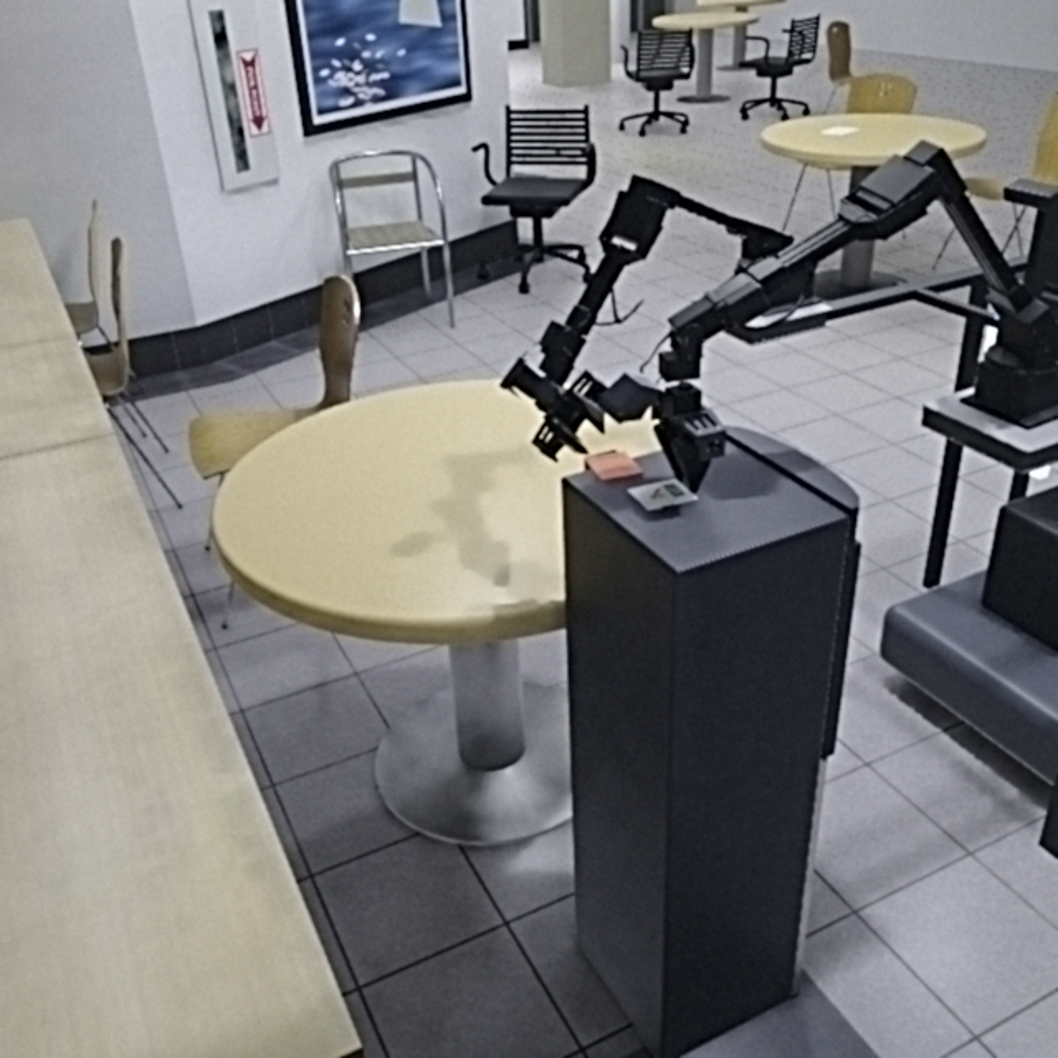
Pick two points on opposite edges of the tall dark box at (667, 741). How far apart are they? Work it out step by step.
Real span ~ 42.4 cm
Endpoints: (570, 745), (838, 736)
Span in pixels = sqrt((838 - 570)**2 + (745 - 736)**2) = 268 px
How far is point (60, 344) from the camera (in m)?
2.869
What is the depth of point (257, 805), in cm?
133.4
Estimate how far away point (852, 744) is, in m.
2.448
